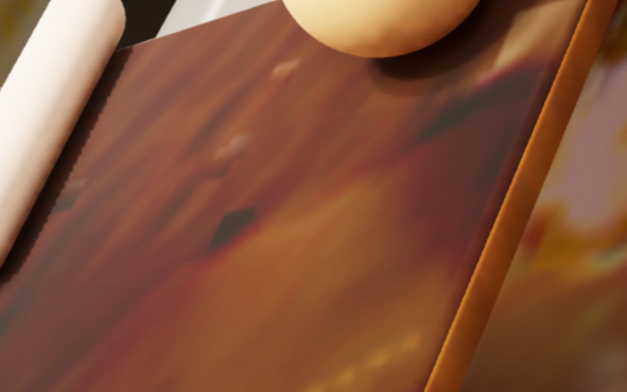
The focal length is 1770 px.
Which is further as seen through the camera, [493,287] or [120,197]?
[120,197]

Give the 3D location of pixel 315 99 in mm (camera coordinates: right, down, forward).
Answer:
(0, -21, 389)

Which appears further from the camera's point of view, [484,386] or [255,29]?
[255,29]

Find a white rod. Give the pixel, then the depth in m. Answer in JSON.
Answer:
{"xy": [39, 126], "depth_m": 0.443}

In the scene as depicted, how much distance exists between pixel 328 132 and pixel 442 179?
0.045 metres

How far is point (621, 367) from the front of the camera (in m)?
0.274

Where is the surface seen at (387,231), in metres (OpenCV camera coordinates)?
(0.014, 0.007, 0.338)

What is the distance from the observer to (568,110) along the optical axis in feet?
1.111

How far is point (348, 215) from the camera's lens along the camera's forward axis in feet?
1.150

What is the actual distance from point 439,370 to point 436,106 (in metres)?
0.069

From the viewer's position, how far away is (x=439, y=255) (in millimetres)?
323

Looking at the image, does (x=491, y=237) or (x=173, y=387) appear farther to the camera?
(x=173, y=387)

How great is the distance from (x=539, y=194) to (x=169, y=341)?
90mm

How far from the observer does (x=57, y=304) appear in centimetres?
40.4

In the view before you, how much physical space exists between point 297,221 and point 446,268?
2.00 inches

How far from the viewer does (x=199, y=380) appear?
1.138ft

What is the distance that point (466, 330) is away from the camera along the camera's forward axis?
12.26 inches

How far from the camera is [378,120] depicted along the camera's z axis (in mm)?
366
